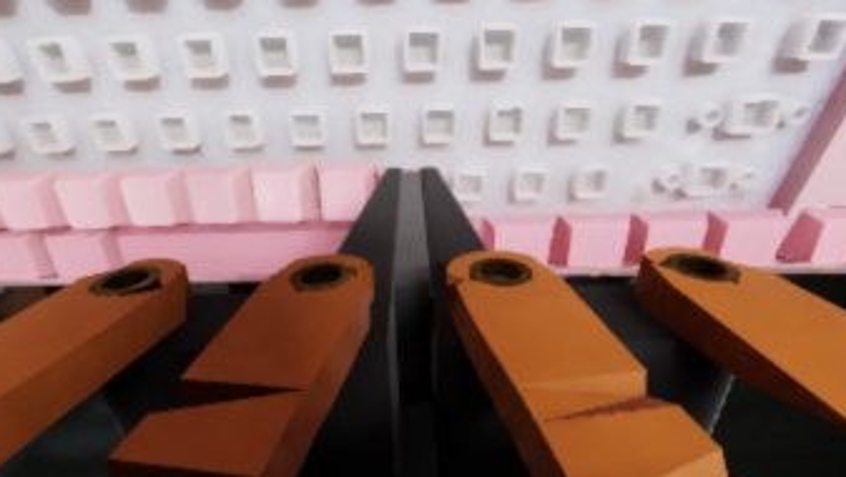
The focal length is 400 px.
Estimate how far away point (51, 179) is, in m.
0.117
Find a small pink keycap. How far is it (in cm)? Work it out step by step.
Position in the image: (141, 187)
Opposite edges: (156, 168), (159, 225)
Apparent size = √((159 − 156)² + (225 − 168)²) = 57 px
Actual size ≈ 1.7 cm
Depth = focal length × actual size / apparent size = 400 × 1.7 / 57 = 11.9 cm
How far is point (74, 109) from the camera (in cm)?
11.4
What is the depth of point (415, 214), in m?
0.072
